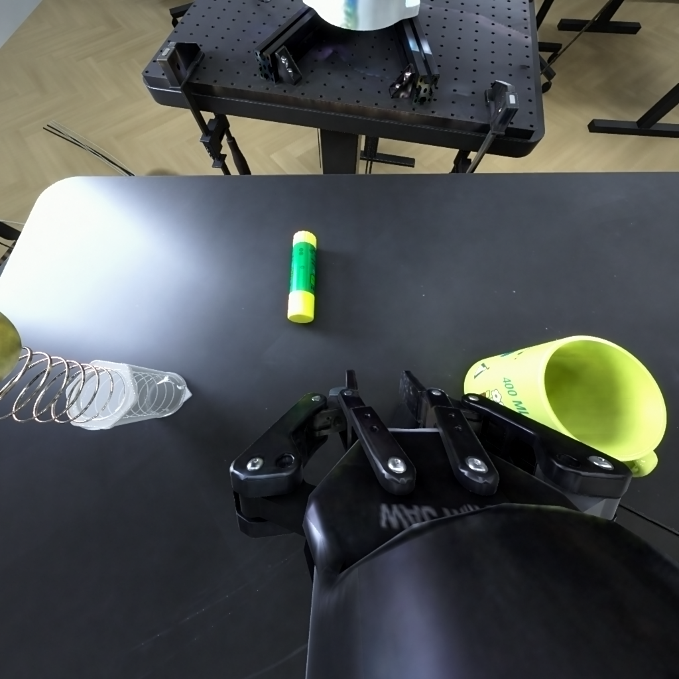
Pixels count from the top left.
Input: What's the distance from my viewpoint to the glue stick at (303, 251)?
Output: About 9.9 inches
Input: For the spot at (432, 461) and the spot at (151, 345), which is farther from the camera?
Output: The spot at (151, 345)
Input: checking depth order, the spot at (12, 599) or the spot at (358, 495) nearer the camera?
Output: The spot at (358, 495)
